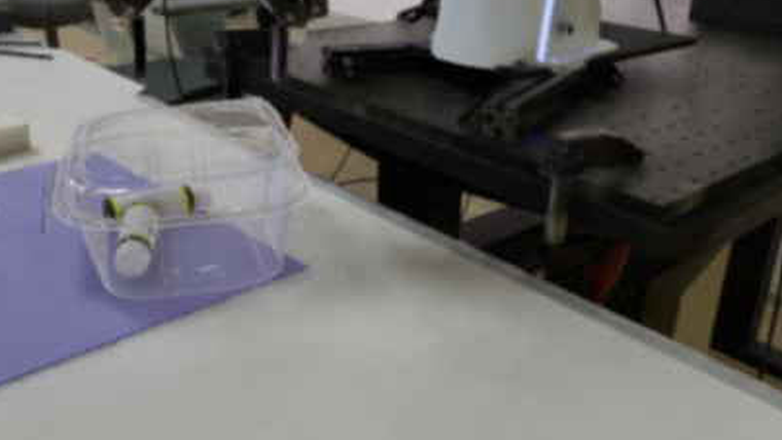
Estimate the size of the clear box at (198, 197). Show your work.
True span ≈ 17.2 cm
Endpoints: (40, 215), (311, 185)
Span in the image = √((311 − 40)² + (215 − 185)²) = 273 px
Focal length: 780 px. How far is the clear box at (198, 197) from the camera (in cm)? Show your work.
Depth = focal length × true span ÷ span in the image = 780 × 17.2 ÷ 273 = 49.1 cm
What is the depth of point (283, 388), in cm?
42.7
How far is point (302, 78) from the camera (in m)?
0.84
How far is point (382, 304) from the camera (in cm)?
51.4
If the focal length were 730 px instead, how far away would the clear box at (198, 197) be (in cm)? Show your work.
Depth = focal length × true span ÷ span in the image = 730 × 17.2 ÷ 273 = 46.0 cm
